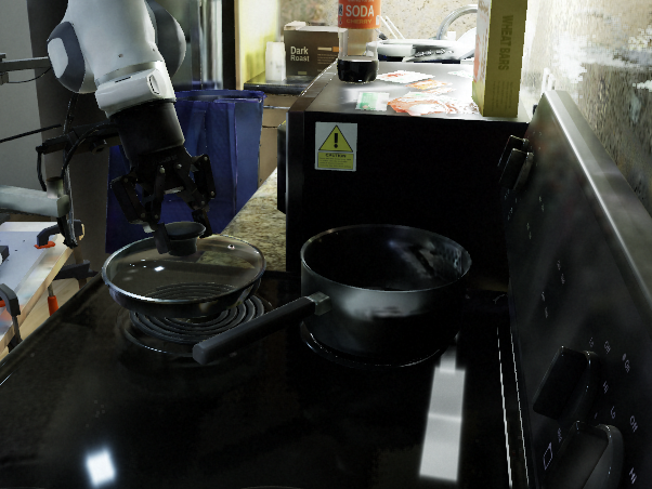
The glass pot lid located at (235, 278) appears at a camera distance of 90.6 cm.
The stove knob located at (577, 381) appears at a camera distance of 43.4 cm.
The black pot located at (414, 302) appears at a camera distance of 82.4 cm.
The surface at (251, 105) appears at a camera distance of 185.7 cm.
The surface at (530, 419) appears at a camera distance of 52.3 cm.
